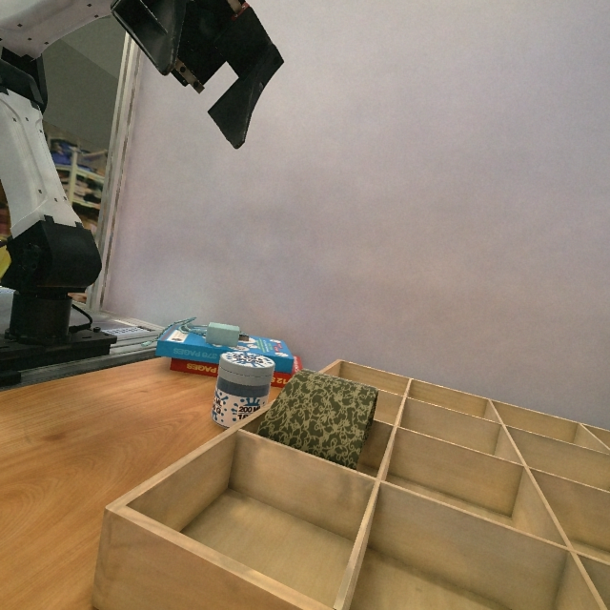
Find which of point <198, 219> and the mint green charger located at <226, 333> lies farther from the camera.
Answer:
That's point <198, 219>.
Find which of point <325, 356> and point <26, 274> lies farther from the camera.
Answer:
That's point <325, 356>.
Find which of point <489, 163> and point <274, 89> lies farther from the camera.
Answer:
That's point <274, 89>.
